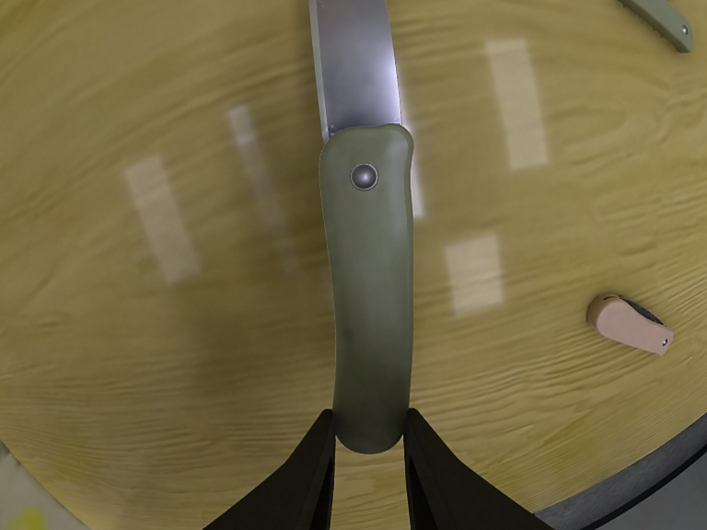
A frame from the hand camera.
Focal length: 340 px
**The green folding knife located at (663, 28) vs the pink folding knife located at (629, 328), which is nearer the lens? Answer in a sentence.**
The green folding knife is the nearer one.

**Estimate how far from the lens the spot at pixel (530, 379) is. (in centimeters) Answer in a sentence.**
That's 17.8 centimeters.

**How far off is the spot at pixel (218, 165) from whoever took this picture (centimeters)? Tell me briefly.**
12.8 centimeters, roughly.

**Is the spot at pixel (214, 144) more in the foreground than the spot at pixel (183, 470)? Write 1 for yes and 0 for no.**
1

**i need the depth for the spot at pixel (158, 59)
(in centimeters) Answer in a sentence.**
The depth is 10.9 centimeters.

